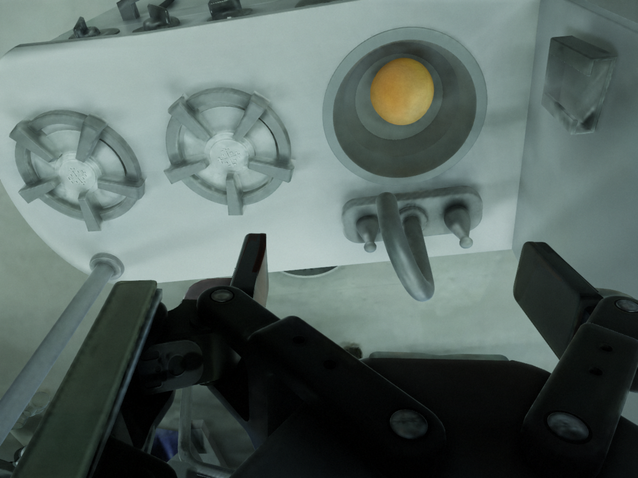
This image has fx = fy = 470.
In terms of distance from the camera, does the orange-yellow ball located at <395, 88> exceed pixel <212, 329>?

yes

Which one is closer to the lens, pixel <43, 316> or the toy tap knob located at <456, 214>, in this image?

the toy tap knob located at <456, 214>

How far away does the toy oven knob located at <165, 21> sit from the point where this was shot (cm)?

46.4cm

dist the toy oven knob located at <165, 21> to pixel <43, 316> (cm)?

114.5cm

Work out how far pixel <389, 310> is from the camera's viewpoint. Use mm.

1264mm

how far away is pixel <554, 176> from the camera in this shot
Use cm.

41.9cm

